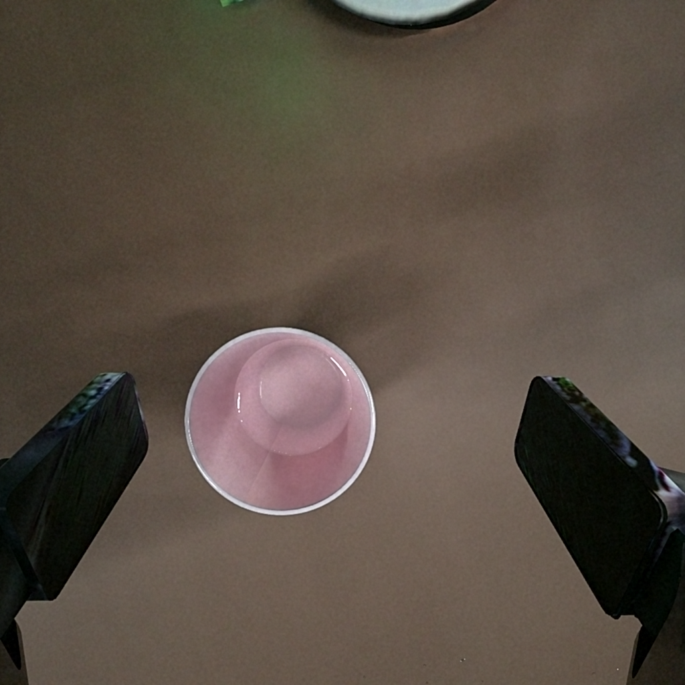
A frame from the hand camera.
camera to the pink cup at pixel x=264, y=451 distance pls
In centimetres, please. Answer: Around 21 centimetres.
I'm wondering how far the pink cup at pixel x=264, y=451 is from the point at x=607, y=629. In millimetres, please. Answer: Around 247 millimetres.
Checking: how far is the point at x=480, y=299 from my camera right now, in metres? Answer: Around 0.24 metres.
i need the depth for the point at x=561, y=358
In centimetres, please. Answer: Around 25 centimetres.
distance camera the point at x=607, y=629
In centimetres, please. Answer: Around 26 centimetres.
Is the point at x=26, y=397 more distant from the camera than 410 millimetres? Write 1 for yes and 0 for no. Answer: 0
